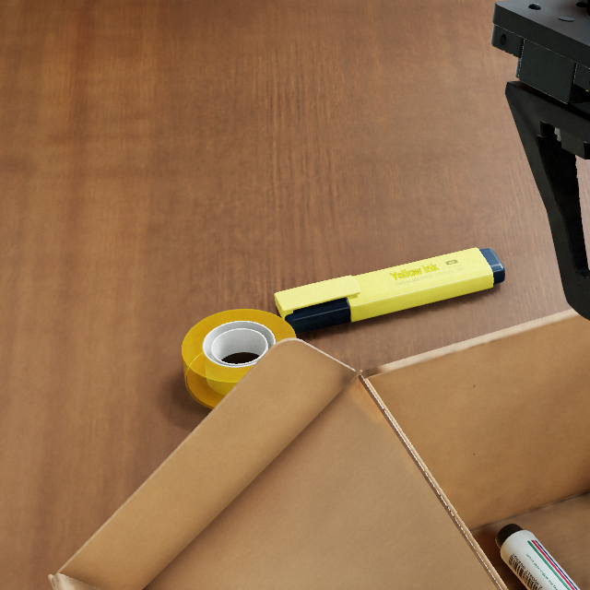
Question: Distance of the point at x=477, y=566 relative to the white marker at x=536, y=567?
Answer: Roughly 11.3 cm.

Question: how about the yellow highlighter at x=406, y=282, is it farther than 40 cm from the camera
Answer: Yep.

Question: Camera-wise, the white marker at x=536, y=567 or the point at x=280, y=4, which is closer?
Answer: The white marker at x=536, y=567.

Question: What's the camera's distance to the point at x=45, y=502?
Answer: Roughly 76.2 cm.

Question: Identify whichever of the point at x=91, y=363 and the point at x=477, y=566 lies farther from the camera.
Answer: The point at x=91, y=363.

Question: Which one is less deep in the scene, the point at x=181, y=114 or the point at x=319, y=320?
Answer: The point at x=319, y=320.

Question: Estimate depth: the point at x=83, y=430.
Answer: Roughly 79.8 cm.

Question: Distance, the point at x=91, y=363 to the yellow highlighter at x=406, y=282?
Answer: Roughly 15.9 cm.

